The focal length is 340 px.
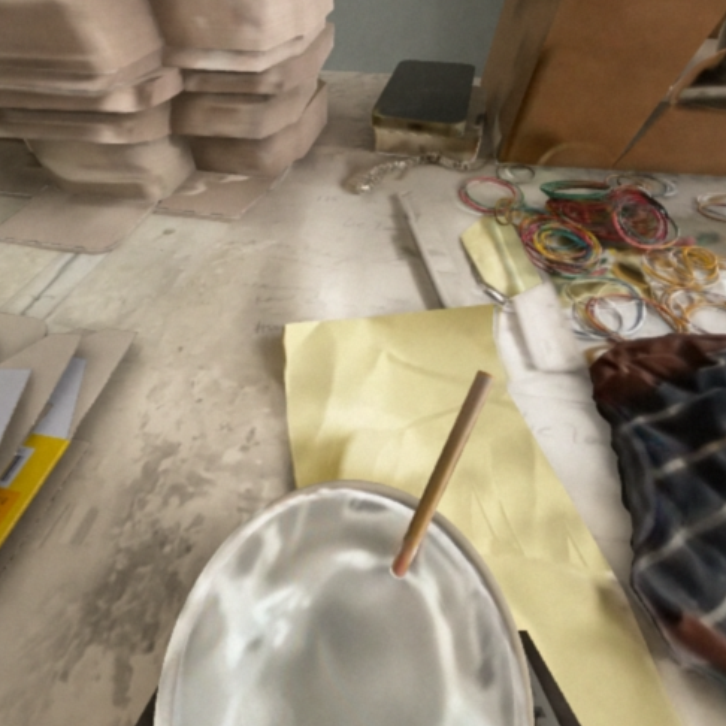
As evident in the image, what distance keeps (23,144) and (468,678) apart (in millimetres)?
509

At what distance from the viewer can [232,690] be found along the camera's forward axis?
65mm

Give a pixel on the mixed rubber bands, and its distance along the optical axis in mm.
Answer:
(574, 265), 210 mm

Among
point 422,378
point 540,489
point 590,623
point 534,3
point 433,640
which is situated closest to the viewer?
point 433,640

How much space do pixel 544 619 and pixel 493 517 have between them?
3.4cm

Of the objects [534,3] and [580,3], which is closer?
[580,3]

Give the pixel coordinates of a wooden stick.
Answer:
[462, 420]

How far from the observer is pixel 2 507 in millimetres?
128

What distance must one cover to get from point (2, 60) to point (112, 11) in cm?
7.6

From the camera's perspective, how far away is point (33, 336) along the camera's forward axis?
0.176 meters

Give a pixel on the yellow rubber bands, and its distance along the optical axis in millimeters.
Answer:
(672, 259), 223 millimeters

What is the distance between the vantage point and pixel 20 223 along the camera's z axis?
24.9 centimetres

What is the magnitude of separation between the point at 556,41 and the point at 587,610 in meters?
0.331

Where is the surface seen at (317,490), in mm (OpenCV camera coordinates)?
(-12, 33, 86)

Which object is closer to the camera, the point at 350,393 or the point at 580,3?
the point at 350,393

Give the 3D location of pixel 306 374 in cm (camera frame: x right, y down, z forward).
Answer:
(-2.8, 0.6, 16.8)

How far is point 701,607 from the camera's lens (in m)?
0.113

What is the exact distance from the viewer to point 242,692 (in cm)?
6.5

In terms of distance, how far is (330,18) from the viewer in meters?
1.083

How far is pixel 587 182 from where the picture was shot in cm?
25.7
